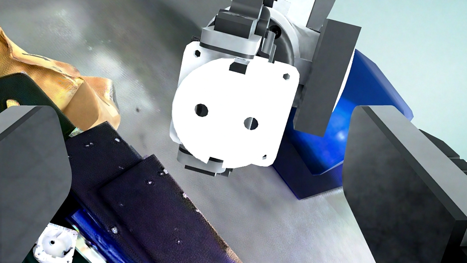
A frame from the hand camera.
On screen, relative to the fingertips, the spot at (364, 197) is lower.
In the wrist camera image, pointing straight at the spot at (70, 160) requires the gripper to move down.
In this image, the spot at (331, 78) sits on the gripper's right.
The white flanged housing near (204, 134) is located 5.8 centimetres from the end effector's fingertips.
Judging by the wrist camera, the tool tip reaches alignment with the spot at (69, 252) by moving down.
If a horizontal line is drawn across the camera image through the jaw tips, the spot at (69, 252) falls below it.
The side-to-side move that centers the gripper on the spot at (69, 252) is 19.6 centimetres to the left.
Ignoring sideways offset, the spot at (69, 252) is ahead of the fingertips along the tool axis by 25.5 centimetres.
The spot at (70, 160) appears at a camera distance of 46.5 centimetres.
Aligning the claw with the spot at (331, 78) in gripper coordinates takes 8.2 centimetres to the right and 5.1 centimetres down.
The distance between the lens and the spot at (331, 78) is 27.8 centimetres.
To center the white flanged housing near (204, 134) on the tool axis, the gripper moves 0.5 centimetres to the left and 2.4 centimetres down.
